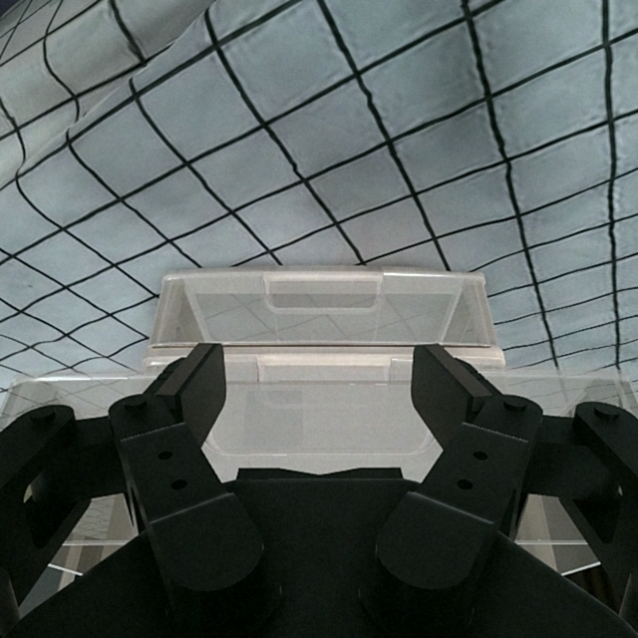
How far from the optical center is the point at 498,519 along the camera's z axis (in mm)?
72

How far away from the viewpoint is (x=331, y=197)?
0.871 ft

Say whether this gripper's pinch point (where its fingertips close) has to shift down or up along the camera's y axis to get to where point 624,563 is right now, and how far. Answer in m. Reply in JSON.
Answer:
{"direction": "down", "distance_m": 0.029}

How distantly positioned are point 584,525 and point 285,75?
197mm

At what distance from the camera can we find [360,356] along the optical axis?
275 millimetres

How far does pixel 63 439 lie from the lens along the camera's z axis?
10.1 centimetres

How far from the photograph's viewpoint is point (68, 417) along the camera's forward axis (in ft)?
0.343

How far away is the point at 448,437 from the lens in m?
0.127

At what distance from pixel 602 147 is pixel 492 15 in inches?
3.61

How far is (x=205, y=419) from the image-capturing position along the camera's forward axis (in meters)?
0.136

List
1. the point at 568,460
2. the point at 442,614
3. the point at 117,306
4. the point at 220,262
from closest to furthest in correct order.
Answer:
the point at 442,614, the point at 568,460, the point at 220,262, the point at 117,306

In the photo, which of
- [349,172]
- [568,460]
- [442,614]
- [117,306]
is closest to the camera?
[442,614]

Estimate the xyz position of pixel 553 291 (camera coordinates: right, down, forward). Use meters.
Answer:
(0.165, -0.019, 0.334)

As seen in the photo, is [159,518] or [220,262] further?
[220,262]

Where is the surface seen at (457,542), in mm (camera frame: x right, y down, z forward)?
(18, 29, 61)

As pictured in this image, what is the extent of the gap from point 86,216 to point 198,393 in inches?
7.67

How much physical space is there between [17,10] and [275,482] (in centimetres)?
35.3

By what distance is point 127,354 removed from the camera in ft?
1.321

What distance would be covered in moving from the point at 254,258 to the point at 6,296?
182mm

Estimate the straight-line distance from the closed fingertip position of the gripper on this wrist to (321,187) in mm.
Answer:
135

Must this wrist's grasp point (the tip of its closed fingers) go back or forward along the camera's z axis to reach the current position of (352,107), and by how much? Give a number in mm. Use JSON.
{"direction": "forward", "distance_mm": 65}

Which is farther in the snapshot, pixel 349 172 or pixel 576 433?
pixel 349 172

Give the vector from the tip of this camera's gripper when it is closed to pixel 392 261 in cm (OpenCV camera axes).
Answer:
(4.8, -5.4, 15.5)

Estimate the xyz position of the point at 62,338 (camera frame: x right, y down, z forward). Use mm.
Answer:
(-205, 15, 378)

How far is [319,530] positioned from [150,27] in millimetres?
239

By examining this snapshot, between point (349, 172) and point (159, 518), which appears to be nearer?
point (159, 518)

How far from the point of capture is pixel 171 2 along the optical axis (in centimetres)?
21.8
